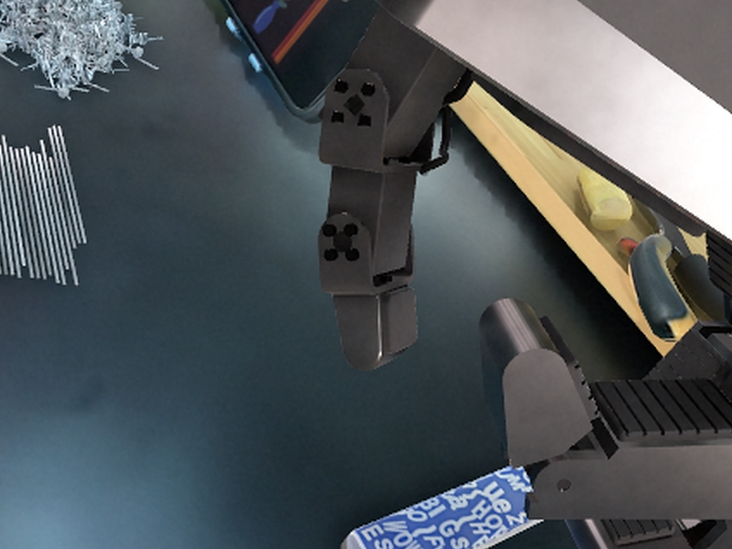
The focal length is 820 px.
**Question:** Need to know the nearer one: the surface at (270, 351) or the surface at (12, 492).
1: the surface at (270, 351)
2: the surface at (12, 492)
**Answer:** 2: the surface at (12, 492)

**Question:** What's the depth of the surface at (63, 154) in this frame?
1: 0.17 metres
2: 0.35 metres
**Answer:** 2: 0.35 metres

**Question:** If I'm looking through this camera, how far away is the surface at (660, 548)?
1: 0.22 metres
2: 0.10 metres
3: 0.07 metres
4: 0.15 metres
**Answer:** 1: 0.22 metres

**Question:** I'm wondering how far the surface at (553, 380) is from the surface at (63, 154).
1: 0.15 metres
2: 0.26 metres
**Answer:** 2: 0.26 metres

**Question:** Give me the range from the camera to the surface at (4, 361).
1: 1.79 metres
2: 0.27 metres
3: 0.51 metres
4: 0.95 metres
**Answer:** 2: 0.27 metres

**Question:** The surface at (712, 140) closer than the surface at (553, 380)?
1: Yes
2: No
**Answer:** 1: Yes

